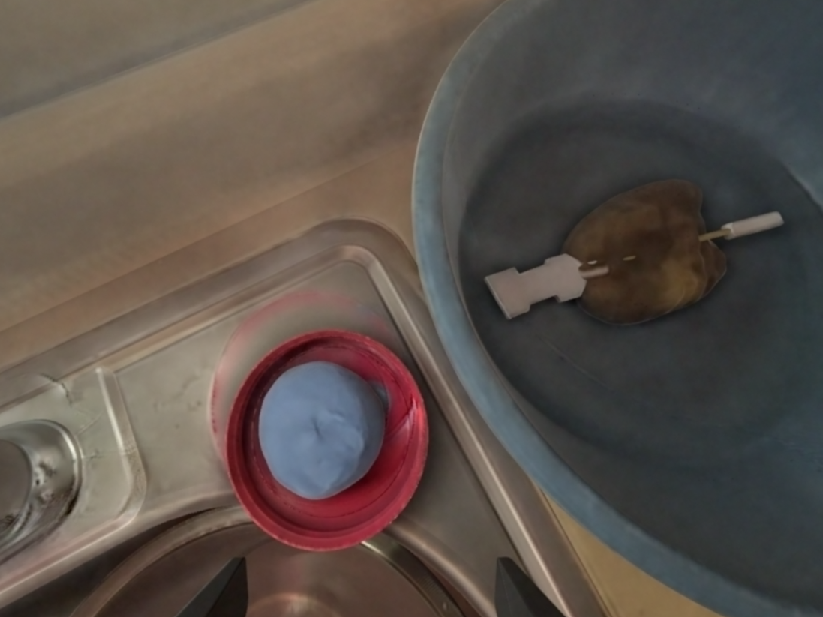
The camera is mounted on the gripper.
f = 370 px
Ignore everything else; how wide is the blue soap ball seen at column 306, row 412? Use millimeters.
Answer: 54 millimeters
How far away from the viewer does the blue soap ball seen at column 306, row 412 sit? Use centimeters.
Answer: 15.4 centimeters
